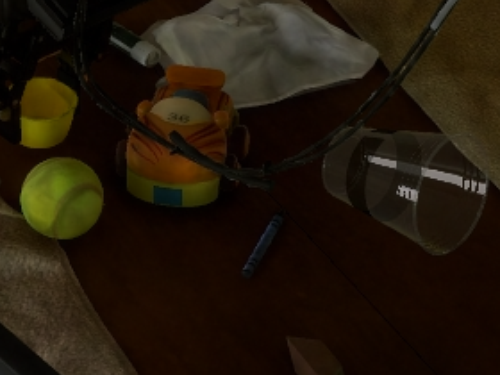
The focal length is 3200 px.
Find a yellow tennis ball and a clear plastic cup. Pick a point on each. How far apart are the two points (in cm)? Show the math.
Yellow tennis ball: pixel (54, 186), depth ≈ 246.0 cm
Clear plastic cup: pixel (454, 183), depth ≈ 253.0 cm
Difference in the image plane ≈ 31.2 cm
Depth difference = 253.0 - 246.0 = 7.0 cm
Total distance = √(difference in the image plane² + depth difference²) = √(31.2² + 7.0²) = 32.0 cm
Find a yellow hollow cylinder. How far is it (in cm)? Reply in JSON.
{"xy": [56, 106], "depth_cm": 259.9}
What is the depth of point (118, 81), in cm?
268.2
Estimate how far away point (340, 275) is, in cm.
247.0
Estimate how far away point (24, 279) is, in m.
2.44
